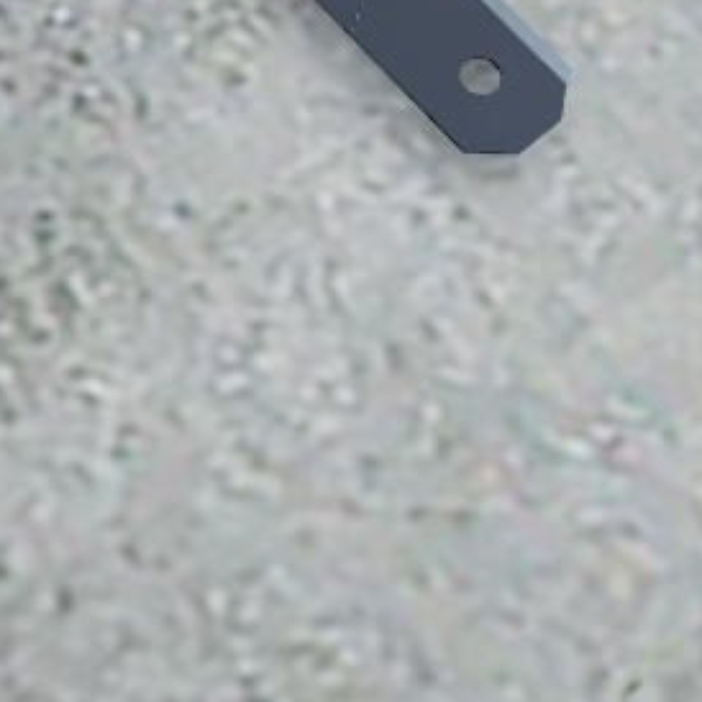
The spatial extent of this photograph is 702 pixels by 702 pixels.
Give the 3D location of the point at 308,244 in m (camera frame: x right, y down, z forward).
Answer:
(-0.005, -0.013, 0.145)

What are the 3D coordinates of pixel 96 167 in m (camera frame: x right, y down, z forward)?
(-0.031, -0.022, 0.144)

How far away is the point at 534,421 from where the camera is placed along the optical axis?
0.141 meters

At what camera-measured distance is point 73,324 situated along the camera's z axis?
0.138m

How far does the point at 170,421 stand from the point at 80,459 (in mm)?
11

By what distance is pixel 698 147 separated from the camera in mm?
154

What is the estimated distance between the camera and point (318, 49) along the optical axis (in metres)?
0.152

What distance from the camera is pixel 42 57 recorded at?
148 mm

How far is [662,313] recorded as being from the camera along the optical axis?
147 mm

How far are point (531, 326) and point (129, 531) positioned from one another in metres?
0.052

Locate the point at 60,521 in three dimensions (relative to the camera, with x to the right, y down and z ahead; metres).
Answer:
(-0.032, 0.019, 0.131)

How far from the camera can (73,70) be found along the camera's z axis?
148 mm

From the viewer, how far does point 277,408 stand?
0.453 feet

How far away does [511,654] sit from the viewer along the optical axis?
133 mm
